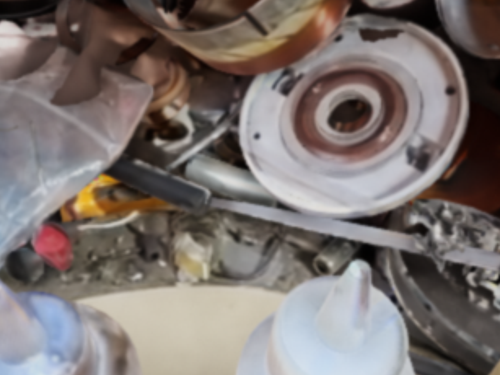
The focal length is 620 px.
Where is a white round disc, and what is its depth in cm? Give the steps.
Position in the image: (414, 155)
Edge pixels: (260, 185), (455, 56)
Size in pixels = √((455 - 260)² + (185 - 56)²) = 234 px
Real size ≈ 10.6 cm
Depth = focal length · real size / size in pixels = 620 · 10.6 / 234 = 28.1 cm
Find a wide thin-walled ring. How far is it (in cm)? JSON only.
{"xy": [292, 22], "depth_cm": 27.6}
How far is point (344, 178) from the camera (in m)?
0.278
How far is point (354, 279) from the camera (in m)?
0.108
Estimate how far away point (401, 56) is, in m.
0.293
